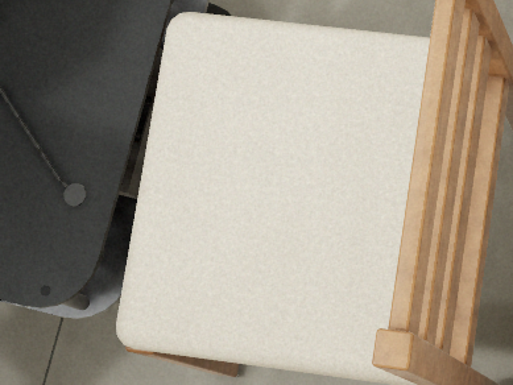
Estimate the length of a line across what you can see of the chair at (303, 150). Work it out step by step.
Physical span ~ 41.7 cm
Edge pixels: (150, 124), (495, 184)
Span in the image = sqrt((495 - 150)**2 + (184 - 124)**2) = 350 px
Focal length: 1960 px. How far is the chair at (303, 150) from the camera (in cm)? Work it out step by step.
Depth = focal length * physical span / span in the image = 1960 * 41.7 / 350 = 233.5 cm
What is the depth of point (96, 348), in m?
2.784
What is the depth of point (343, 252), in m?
2.279
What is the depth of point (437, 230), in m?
1.975
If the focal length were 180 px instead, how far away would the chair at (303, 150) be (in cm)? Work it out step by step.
Depth = focal length * physical span / span in the image = 180 * 41.7 / 350 = 21.4 cm
